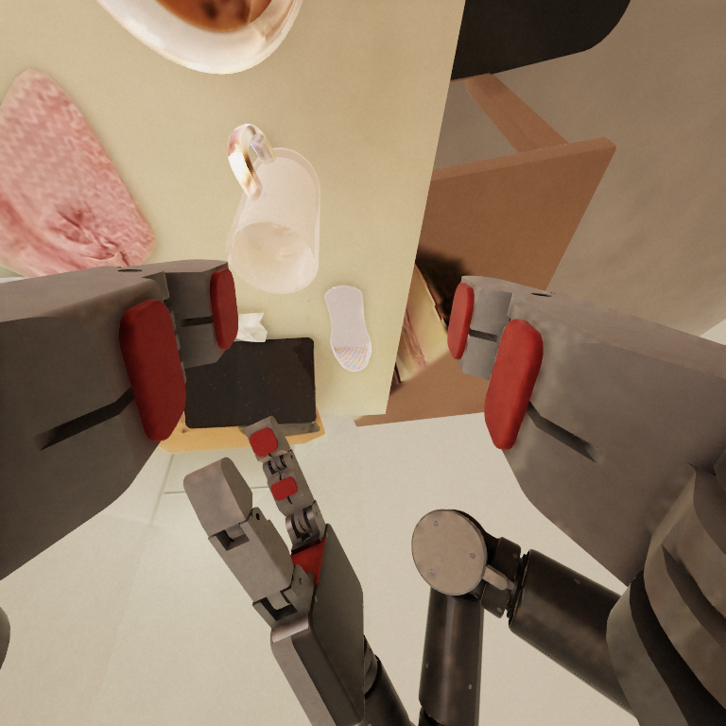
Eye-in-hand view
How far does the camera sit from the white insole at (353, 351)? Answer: Around 0.593 metres.
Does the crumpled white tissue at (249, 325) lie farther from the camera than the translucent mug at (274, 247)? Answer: Yes.
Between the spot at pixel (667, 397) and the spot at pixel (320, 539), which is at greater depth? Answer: The spot at pixel (320, 539).
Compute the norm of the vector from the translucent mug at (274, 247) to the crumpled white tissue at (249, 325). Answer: Around 0.210 metres.
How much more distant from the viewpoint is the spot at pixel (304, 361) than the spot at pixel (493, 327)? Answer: Around 0.455 metres.
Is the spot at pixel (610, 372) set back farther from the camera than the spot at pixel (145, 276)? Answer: No.
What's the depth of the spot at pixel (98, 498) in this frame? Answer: Around 0.054 metres.
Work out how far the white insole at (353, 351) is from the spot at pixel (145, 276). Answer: Around 0.519 metres.
